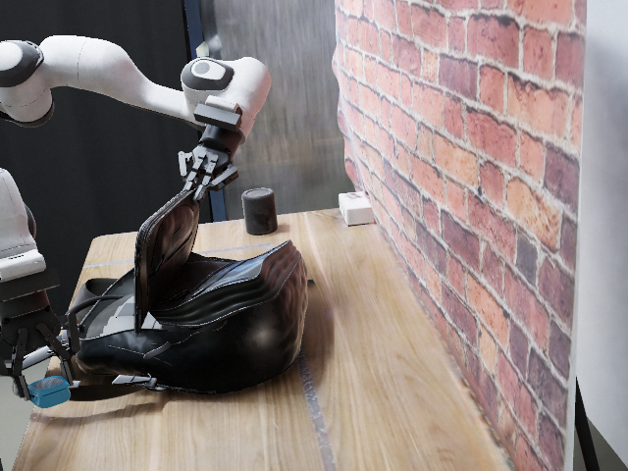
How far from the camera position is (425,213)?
1733 millimetres

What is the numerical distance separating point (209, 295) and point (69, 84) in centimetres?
66.0

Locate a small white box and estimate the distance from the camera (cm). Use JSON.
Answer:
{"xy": [354, 214], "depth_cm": 232.0}

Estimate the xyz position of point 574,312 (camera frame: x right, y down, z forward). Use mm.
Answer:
(309, 91, 1087)

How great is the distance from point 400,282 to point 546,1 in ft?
3.062

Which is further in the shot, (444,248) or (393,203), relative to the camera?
(393,203)

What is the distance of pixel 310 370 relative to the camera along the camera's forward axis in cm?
163.1

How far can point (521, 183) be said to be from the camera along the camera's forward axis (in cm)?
126.1

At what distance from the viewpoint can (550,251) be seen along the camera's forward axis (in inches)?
45.65

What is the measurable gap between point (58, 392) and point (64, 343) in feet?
1.285

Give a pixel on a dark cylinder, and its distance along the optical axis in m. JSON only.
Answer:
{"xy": [254, 210], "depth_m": 2.301}

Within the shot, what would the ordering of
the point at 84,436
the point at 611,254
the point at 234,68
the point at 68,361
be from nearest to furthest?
the point at 68,361 → the point at 84,436 → the point at 234,68 → the point at 611,254

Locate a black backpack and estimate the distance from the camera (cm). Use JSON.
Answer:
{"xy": [233, 338], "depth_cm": 154.6}

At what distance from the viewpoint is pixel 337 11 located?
7.693 ft

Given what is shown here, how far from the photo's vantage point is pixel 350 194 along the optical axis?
95.58 inches

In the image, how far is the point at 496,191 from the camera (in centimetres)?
136.4

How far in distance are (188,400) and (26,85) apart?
0.760 m

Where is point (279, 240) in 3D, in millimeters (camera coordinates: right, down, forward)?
(-87, 13, 2279)

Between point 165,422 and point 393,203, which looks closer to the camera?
point 165,422

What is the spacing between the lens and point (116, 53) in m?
1.919
